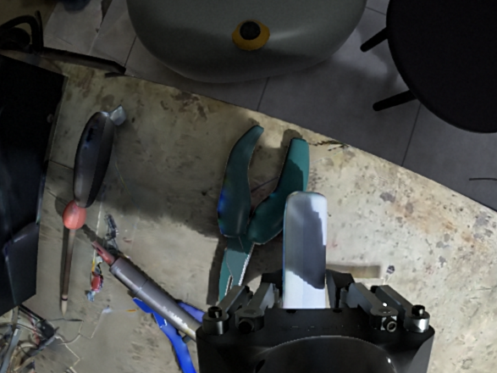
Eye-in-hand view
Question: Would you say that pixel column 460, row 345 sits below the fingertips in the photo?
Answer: Yes.

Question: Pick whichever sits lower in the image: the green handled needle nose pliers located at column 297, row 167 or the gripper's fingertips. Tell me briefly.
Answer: The gripper's fingertips are lower in the image.

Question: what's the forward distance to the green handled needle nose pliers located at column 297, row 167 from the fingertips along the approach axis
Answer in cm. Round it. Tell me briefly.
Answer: About 2 cm along the axis.

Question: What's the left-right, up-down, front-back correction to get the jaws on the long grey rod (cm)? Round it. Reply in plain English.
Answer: 14 cm left, 1 cm down and 1 cm forward, relative to the hand.

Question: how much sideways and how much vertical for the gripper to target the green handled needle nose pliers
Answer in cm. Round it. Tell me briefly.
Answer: It needs 0 cm left and 7 cm up.

